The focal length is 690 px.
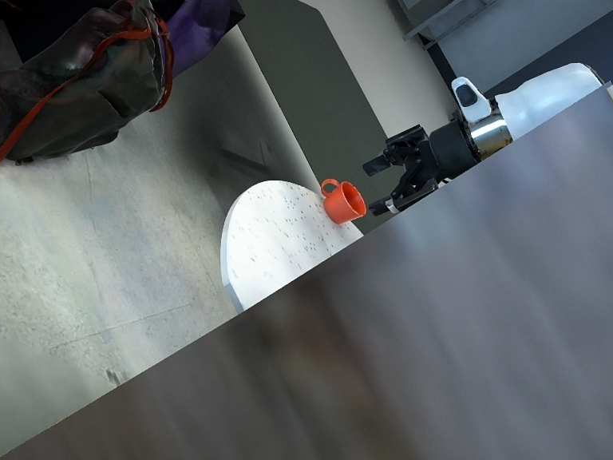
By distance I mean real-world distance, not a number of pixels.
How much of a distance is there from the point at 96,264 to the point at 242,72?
1153 millimetres

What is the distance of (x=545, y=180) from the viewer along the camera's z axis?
0.574 m

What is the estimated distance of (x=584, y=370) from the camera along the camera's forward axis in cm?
57.2

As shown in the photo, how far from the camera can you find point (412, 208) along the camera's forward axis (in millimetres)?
633

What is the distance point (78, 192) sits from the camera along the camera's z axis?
57.47 inches

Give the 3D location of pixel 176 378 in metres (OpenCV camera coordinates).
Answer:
(-0.146, 0.168, 0.784)

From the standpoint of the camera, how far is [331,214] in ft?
3.293

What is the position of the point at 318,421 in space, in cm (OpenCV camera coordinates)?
(1.2, 19.5, 70.1)

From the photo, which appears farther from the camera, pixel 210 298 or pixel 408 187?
pixel 210 298

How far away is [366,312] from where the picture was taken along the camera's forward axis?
66.4 cm

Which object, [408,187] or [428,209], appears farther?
[408,187]

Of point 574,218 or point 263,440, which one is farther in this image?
point 263,440

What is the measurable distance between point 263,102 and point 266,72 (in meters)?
0.191

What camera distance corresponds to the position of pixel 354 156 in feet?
9.165

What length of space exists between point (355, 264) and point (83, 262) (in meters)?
0.859

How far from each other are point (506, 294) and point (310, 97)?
2208 mm

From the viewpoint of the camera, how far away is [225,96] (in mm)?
2178

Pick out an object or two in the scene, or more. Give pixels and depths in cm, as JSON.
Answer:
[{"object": "orange red cup", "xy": [335, 202], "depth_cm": 99.5}, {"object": "backpack", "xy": [85, 106], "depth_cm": 129.3}]
